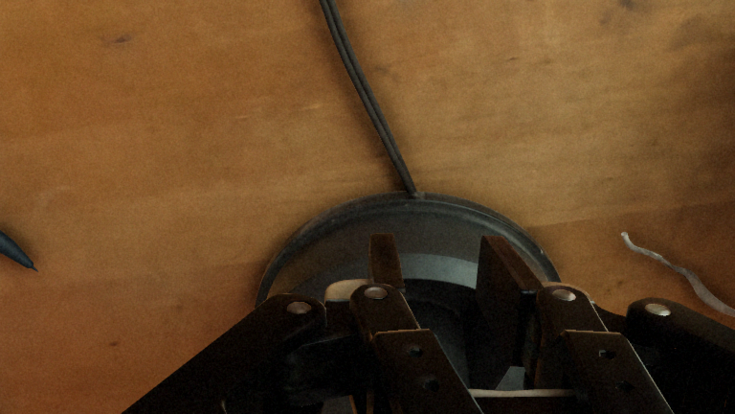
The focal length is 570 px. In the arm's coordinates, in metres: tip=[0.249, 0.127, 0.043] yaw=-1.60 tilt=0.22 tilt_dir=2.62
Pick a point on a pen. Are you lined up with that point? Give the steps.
Pen: at (9, 245)
Going straight down, the gripper lands at: (421, 131)
Offset right in the picture ≈ -0.211 m
Offset up in the picture ≈ -0.077 m
Picture right, in the arm's axes = (cos(yaw), sin(yaw)) = (cos(-1.60), sin(-1.60)) = (-0.029, -1.000)
Picture up, in the arm's axes = (-sin(yaw), cos(yaw)) = (1.000, -0.029)
Move = offset right × picture right + offset up × picture up = -0.211 × (-0.029, -1.000) + (-0.077) × (1.000, -0.029) = (-0.071, 0.213) m
New position = tip + move = (0.249, 0.127) + (-0.071, 0.213) = (0.178, 0.340) m
Length of the move = √((-0.071)² + 0.213²) = 0.225 m
Lined up (within 0.02 m)? 0.225 ≥ 0.02, so no
